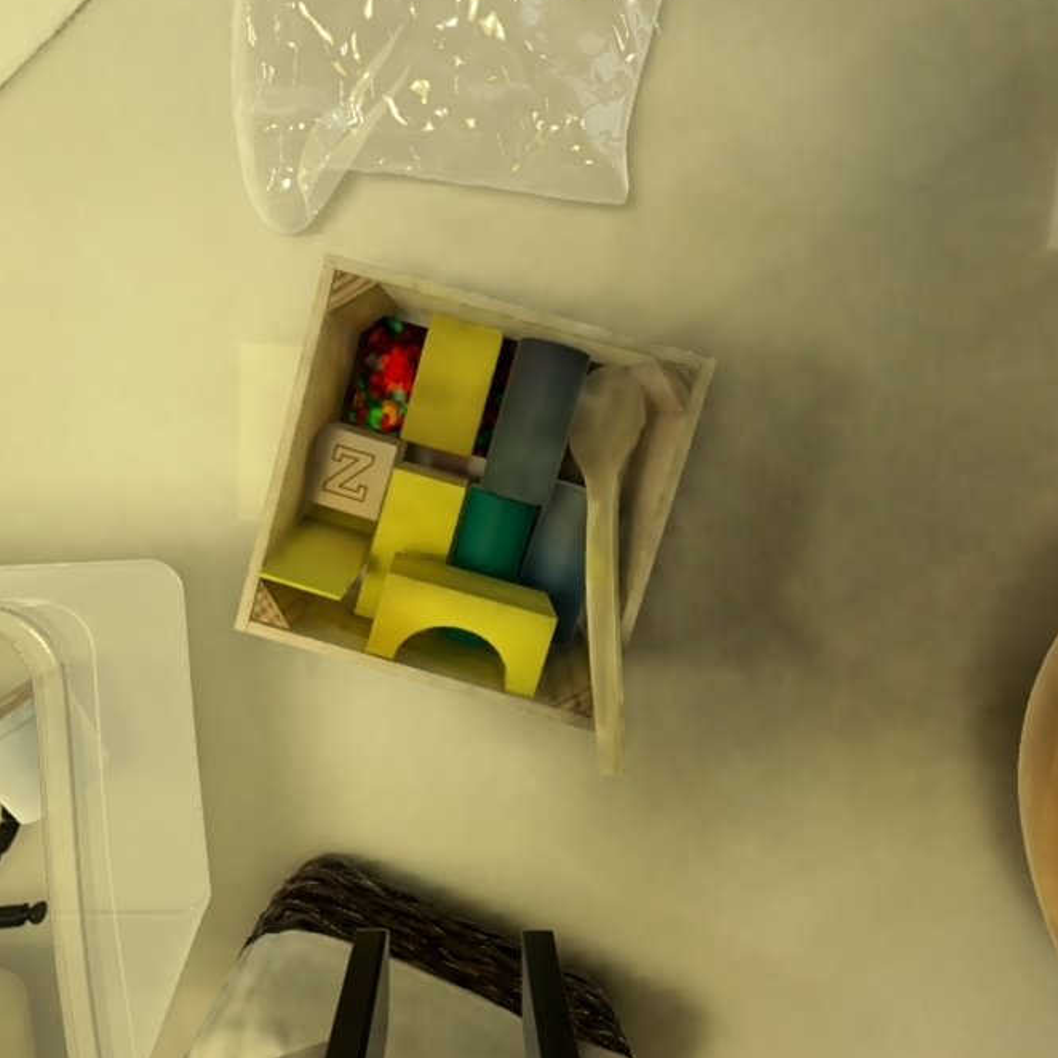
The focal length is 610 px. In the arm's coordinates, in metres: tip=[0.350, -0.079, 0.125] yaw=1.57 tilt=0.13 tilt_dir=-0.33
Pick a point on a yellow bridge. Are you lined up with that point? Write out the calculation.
Yellow bridge: at (429, 593)
Spot straight below the gripper: (469, 682)
Error right in the image ~ -0.012 m
Error up in the image ~ 0.060 m
Image right, in the arm's axes = (cos(yaw), sin(yaw)) = (cos(1.57), sin(1.57)) = (0.001, 1.000)
Image up, in the arm's axes = (-sin(yaw), cos(yaw)) = (-1.000, 0.001)
Move = error right * image right + error up * image up = -0.012 * (0.001, 1.000) + 0.060 * (-1.000, 0.001) = (-0.060, -0.012) m
Target = tip + move = (0.350, -0.079) + (-0.060, -0.012) = (0.290, -0.091) m
Distance to move = sqrt((-0.060)**2 + (-0.012)**2) = 0.061 m
Lined up (within 0.02 m)? 0.061 >= 0.02, so no
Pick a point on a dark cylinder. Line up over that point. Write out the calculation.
Dark cylinder: at (555, 374)
Spot straight below the gripper: (469, 682)
Error right in the image ~ 0.033 m
Error up in the image ~ 0.135 m
Image right, in the arm's axes = (cos(yaw), sin(yaw)) = (cos(1.57), sin(1.57)) = (0.001, 1.000)
Image up, in the arm's axes = (-sin(yaw), cos(yaw)) = (-1.000, 0.001)
Move = error right * image right + error up * image up = 0.033 * (0.001, 1.000) + 0.135 * (-1.000, 0.001) = (-0.135, 0.033) m
Target = tip + move = (0.350, -0.079) + (-0.135, 0.033) = (0.215, -0.046) m
Distance to move = sqrt((-0.135)**2 + 0.033**2) = 0.139 m
Lined up to begin with (within 0.02 m)? 0.139 >= 0.02, so no
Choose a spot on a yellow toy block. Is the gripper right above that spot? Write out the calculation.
Yellow toy block: at (422, 489)
Spot straight below the gripper: (469, 682)
Error right in the image ~ -0.017 m
Error up in the image ~ 0.092 m
Image right, in the arm's axes = (cos(yaw), sin(yaw)) = (cos(1.57), sin(1.57)) = (0.001, 1.000)
Image up, in the arm's axes = (-sin(yaw), cos(yaw)) = (-1.000, 0.001)
Move = error right * image right + error up * image up = -0.017 * (0.001, 1.000) + 0.092 * (-1.000, 0.001) = (-0.092, -0.017) m
Target = tip + move = (0.350, -0.079) + (-0.092, -0.017) = (0.258, -0.096) m
Distance to move = sqrt((-0.092)**2 + (-0.017)**2) = 0.094 m
Lined up (within 0.02 m)? 0.094 >= 0.02, so no
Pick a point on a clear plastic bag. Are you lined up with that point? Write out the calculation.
Clear plastic bag: at (369, 37)
Spot straight below the gripper: (469, 682)
Error right in the image ~ -0.035 m
Error up in the image ~ 0.257 m
Image right, in the arm's axes = (cos(yaw), sin(yaw)) = (cos(1.57), sin(1.57)) = (0.001, 1.000)
Image up, in the arm's axes = (-sin(yaw), cos(yaw)) = (-1.000, 0.001)
Move = error right * image right + error up * image up = -0.035 * (0.001, 1.000) + 0.257 * (-1.000, 0.001) = (-0.257, -0.035) m
Target = tip + move = (0.350, -0.079) + (-0.257, -0.035) = (0.093, -0.114) m
Distance to move = sqrt((-0.257)**2 + (-0.035)**2) = 0.259 m
Lined up (within 0.02 m)? 0.259 >= 0.02, so no
